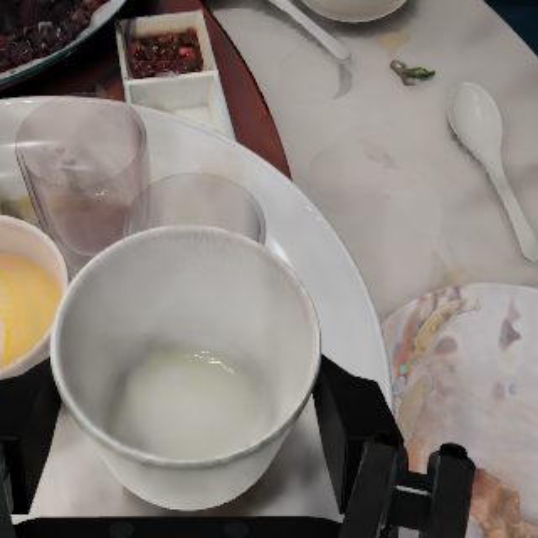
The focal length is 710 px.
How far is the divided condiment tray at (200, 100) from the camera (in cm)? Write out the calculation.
Actual size ≈ 6.6 cm
Edge pixels: (124, 87), (218, 73)
Size in the image = √((218 - 124)² + (87 - 73)²) = 95 px
Depth = focal length · actual size / size in the image = 710 · 6.6 / 95 = 49.3 cm
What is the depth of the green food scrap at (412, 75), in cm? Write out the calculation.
Actual size ≈ 3.1 cm
Edge pixels: (391, 70), (427, 80)
Size in the image = √((427 - 391)² + (80 - 70)²) = 37 px
Depth = focal length · actual size / size in the image = 710 · 3.1 / 37 = 59.5 cm
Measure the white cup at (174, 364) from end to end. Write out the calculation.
Actual size ≈ 7.6 cm
Edge pixels: (110, 470), (252, 240)
Size in the image = √((252 - 110)² + (470 - 240)²) = 270 px
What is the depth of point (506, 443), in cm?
42.0
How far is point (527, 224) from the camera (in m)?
0.510
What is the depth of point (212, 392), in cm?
24.8
